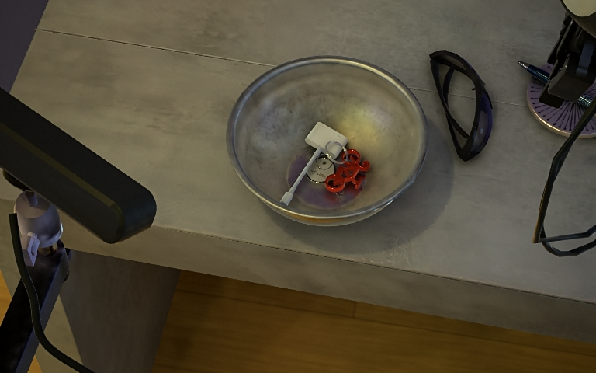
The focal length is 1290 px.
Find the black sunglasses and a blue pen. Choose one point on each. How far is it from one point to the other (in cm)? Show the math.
Black sunglasses: at (452, 59), depth ≈ 138.9 cm
Blue pen: at (527, 66), depth ≈ 138.1 cm
Offset in the image plane ≈ 7.9 cm
Depth offset = 138.9 - 138.1 = 0.8 cm
Straight-line distance = sqrt(offset in the image plane^2 + depth offset^2) = sqrt(7.9^2 + 0.8^2) = 7.9 cm
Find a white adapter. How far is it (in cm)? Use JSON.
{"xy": [317, 140], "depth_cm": 132.7}
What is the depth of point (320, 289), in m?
1.335
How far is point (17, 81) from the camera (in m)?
1.396
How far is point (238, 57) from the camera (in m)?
1.412
